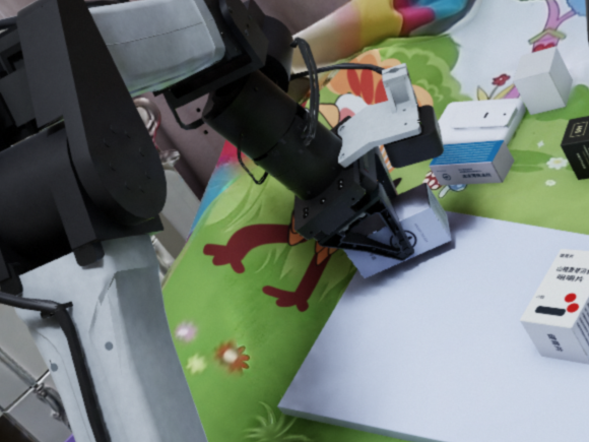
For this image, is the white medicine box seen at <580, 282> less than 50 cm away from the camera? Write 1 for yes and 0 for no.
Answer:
0
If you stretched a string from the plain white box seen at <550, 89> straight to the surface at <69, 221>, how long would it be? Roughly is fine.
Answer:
56 cm
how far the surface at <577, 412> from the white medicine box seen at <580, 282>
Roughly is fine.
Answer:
9 cm
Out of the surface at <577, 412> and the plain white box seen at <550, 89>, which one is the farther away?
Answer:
the plain white box seen at <550, 89>
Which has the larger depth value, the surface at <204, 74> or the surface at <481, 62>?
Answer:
the surface at <481, 62>
